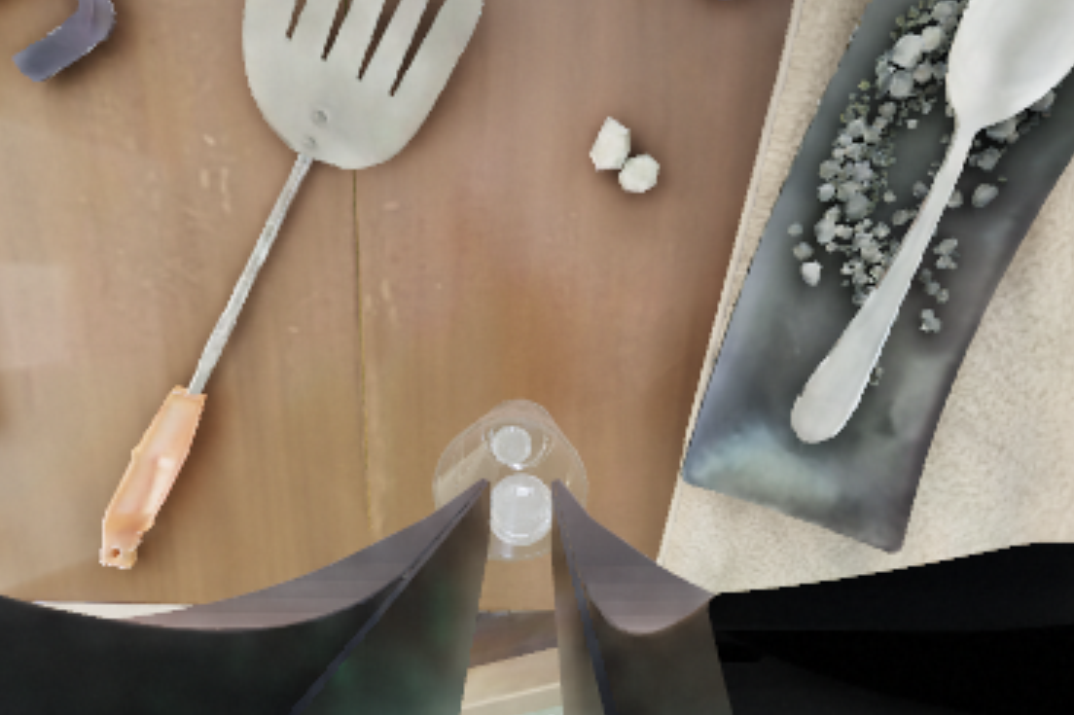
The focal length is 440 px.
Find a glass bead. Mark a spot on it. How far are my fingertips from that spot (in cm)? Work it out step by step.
Where the fingertips would meet: at (517, 494), depth ≈ 12.2 cm
Glass bead: at (523, 512), depth ≈ 11.5 cm
Forward = object depth − fingertip depth = 11.5 − 12.2 = -0.7 cm
Right of the fingertips ≈ 0.2 cm
Down from the fingertips ≈ 0.4 cm
Straight-line distance = √(forward² + right² + down²) = √((-0.7)² + 0.2² + 0.4²) = 0.8 cm
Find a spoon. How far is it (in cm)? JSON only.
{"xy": [1005, 68], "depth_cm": 16.0}
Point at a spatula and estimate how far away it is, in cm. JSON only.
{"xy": [310, 124], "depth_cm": 17.9}
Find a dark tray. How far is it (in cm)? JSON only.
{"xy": [754, 392], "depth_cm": 18.6}
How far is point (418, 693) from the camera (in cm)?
6.0
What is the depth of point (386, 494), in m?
0.217
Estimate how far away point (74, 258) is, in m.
0.197
